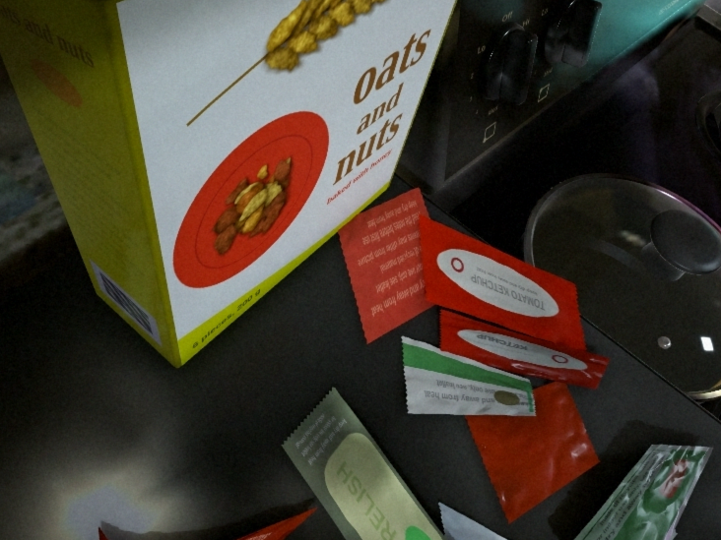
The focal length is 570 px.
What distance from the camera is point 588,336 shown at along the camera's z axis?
0.845ft

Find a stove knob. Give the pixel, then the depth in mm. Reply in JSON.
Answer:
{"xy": [516, 60], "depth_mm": 355}

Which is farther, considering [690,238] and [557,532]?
[690,238]

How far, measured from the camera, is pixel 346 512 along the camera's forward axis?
19.5cm

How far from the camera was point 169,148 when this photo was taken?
0.410ft

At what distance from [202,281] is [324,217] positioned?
0.07 metres

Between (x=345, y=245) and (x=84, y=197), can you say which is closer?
(x=84, y=197)

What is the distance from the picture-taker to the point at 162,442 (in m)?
0.20

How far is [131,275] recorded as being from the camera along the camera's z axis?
175mm

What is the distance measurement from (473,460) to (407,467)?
0.03 metres

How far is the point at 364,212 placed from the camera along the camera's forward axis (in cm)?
27.1

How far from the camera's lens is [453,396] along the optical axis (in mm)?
226

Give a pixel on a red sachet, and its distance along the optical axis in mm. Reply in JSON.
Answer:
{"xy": [267, 538], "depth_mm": 188}

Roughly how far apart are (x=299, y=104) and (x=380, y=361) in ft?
0.38

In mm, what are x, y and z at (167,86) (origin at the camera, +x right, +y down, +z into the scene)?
(-37, -36, 112)

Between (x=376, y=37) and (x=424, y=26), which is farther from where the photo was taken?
(x=424, y=26)

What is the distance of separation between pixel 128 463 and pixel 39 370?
0.05 meters

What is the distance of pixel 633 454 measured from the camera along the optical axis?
231mm

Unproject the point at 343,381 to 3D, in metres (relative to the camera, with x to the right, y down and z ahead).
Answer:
(-0.007, 0.044, 0.225)
